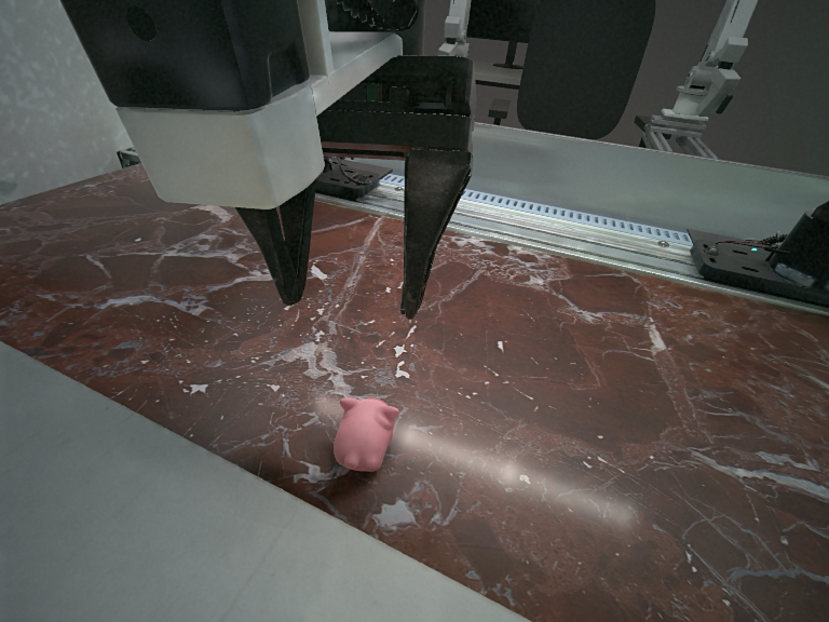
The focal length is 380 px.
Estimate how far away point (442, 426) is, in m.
0.247
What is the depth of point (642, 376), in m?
0.295
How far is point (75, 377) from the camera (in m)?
0.258
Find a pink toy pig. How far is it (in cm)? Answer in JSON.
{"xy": [359, 417], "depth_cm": 21.6}
